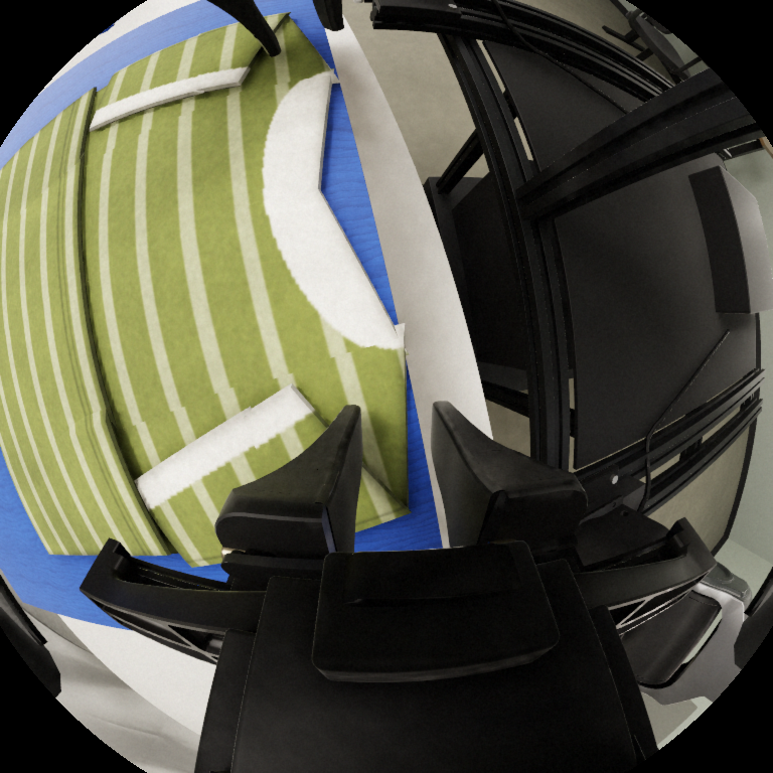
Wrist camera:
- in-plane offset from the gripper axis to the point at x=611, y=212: 235 mm right and 127 mm up
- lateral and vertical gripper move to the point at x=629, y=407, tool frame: 263 mm right and 73 mm down
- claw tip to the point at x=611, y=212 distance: 324 mm
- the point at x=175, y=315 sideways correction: 97 mm left
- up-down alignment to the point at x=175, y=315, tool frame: 46 mm up
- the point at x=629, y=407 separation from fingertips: 300 mm
